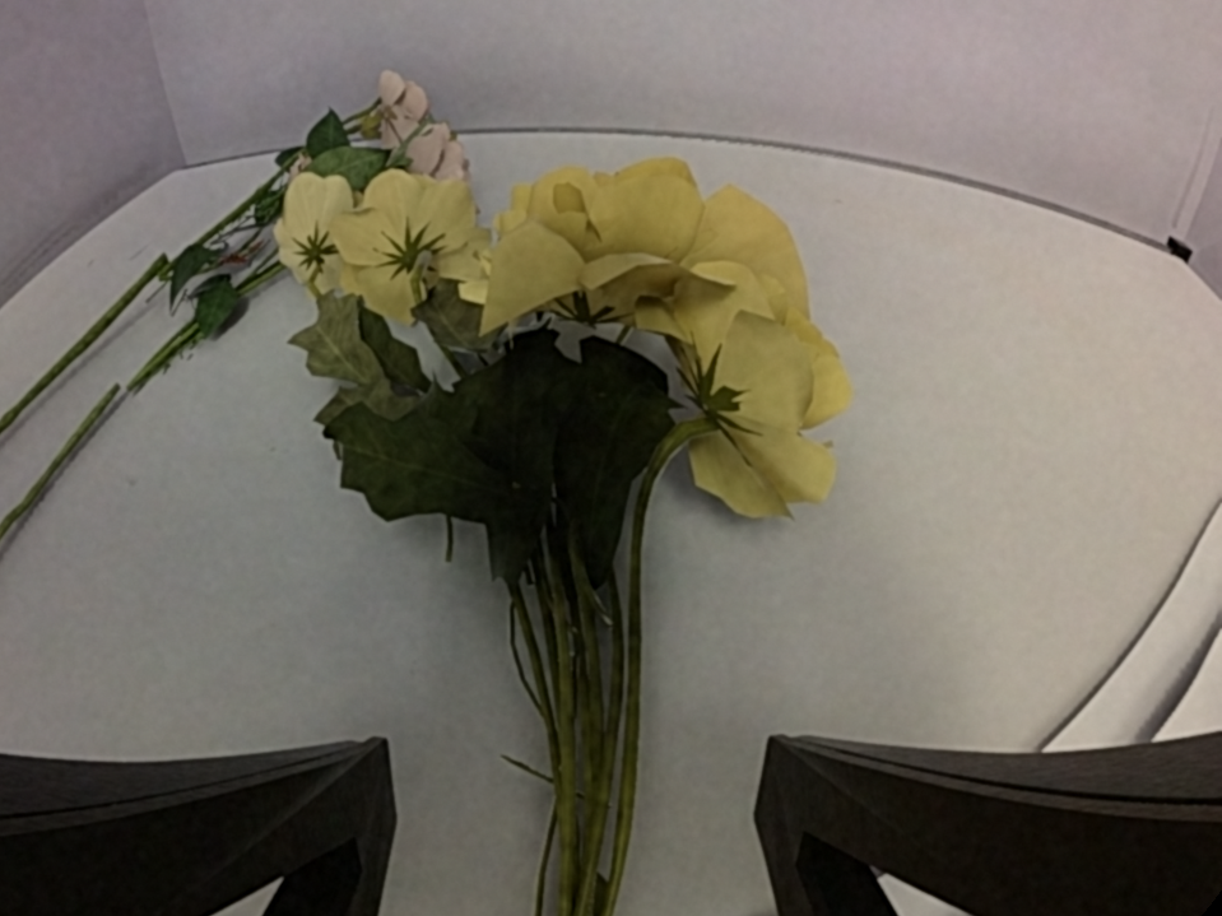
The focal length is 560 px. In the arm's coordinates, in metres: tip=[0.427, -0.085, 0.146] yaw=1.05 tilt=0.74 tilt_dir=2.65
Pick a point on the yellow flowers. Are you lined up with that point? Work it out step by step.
Yellow flowers: at (723, 266)
Spot straight below the gripper: (581, 822)
Error right in the picture ~ 0.031 m
Error up in the picture ~ 0.091 m
Picture right, in the arm's axes = (cos(yaw), sin(yaw)) = (cos(1.05), sin(1.05)) = (0.498, 0.867)
Picture up, in the arm's axes = (-sin(yaw), cos(yaw)) = (-0.867, 0.498)
Move = error right * picture right + error up * picture up = 0.031 * (0.498, 0.867) + 0.091 * (-0.867, 0.498) = (-0.063, 0.072) m
New position = tip + move = (0.427, -0.085) + (-0.063, 0.072) = (0.364, -0.013) m
Distance to move = sqrt((-0.063)**2 + 0.072**2) = 0.096 m
Lined up (within 0.02 m)? 0.096 >= 0.02, so no
